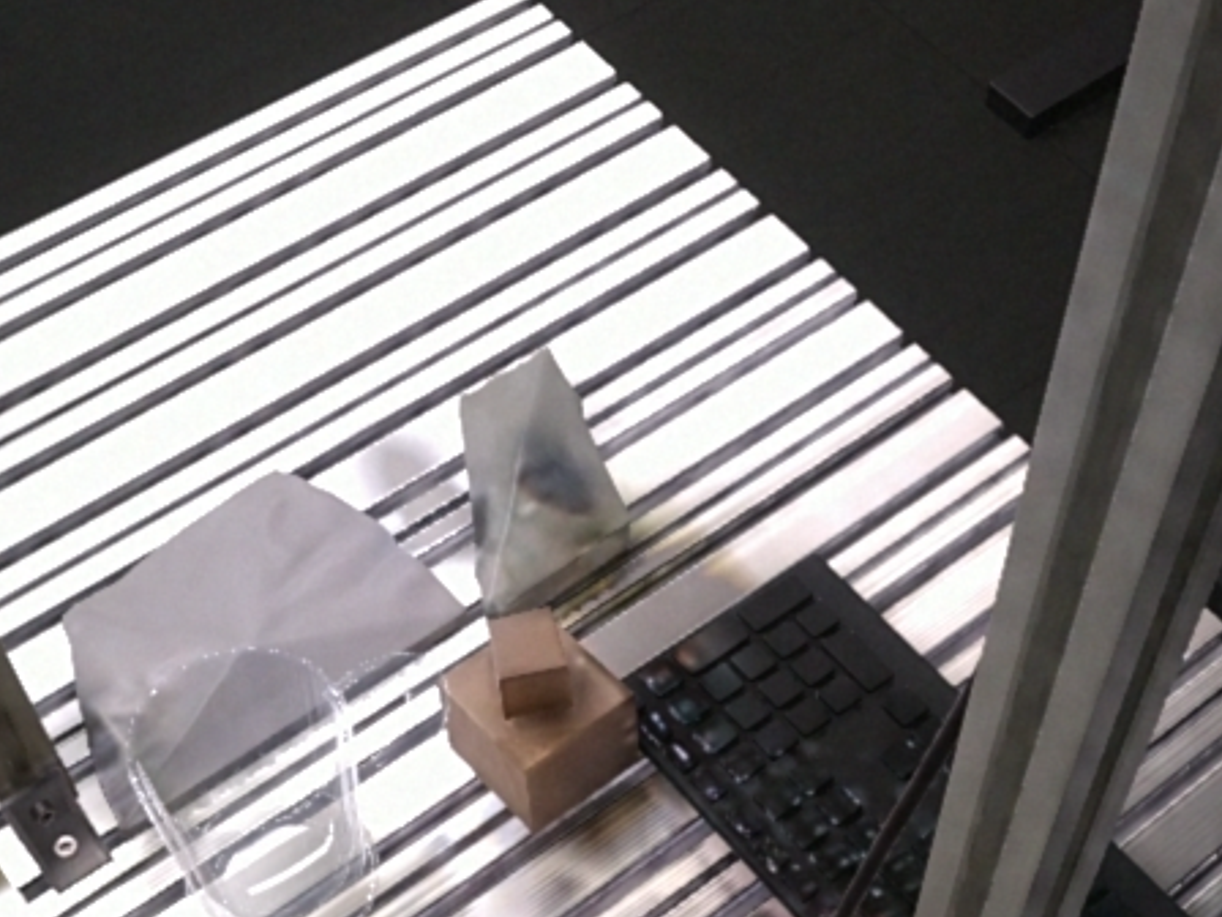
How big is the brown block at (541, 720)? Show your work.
Real span ≈ 8.5 cm
Edge pixels: (477, 655), (604, 785)
Span in pixels = √((604 - 477)² + (785 - 655)²) = 182 px
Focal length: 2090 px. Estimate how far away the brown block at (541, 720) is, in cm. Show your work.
Distance = focal length × real span / span in pixels = 2090 × 8.5 / 182 = 97.6 cm
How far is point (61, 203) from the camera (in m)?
2.13
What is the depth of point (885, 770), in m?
0.95
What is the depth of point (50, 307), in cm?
109.3
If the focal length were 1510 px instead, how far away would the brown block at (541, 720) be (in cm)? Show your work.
Distance = focal length × real span / span in pixels = 1510 × 8.5 / 182 = 70.5 cm
